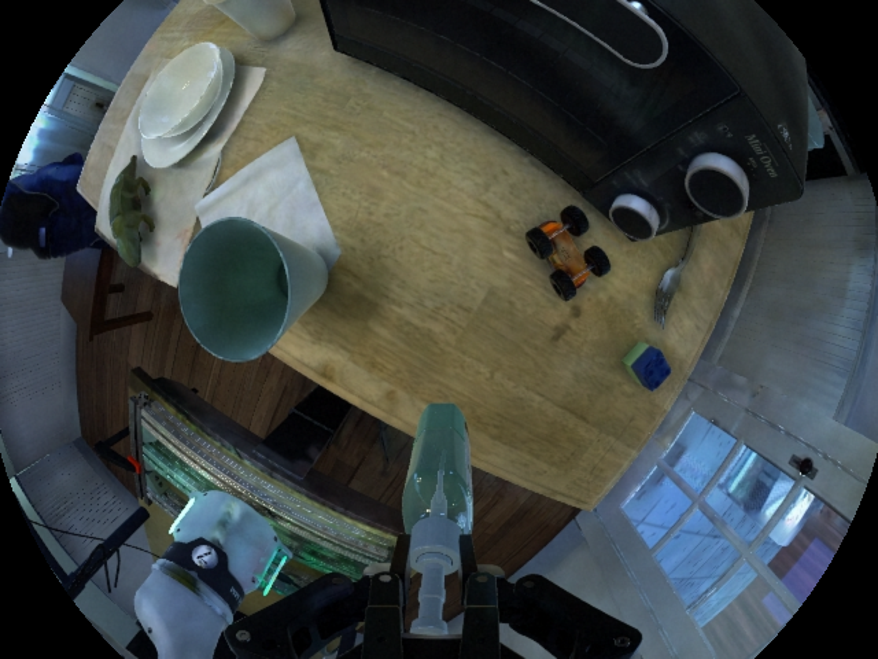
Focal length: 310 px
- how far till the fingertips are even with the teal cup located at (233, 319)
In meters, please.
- The along-axis distance from the fingertips to the teal cup located at (233, 319) works out to 0.05 meters.
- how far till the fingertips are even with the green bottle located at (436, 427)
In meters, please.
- The along-axis distance from the fingertips to the green bottle located at (436, 427) works out to 0.06 meters.
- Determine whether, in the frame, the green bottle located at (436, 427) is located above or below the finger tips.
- The green bottle located at (436, 427) appears above the finger tips in the frame.
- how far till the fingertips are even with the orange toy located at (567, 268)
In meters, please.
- The along-axis distance from the fingertips to the orange toy located at (567, 268) works out to 0.09 meters.
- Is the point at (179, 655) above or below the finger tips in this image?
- In the image, the point at (179, 655) is below the finger tips.
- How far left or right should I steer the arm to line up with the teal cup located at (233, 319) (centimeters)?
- The left/right gap between the gripper fingers and the teal cup located at (233, 319) measures 15 centimeters to the left.
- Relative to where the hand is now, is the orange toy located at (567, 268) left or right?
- Measured against the claw, the orange toy located at (567, 268) lies right.
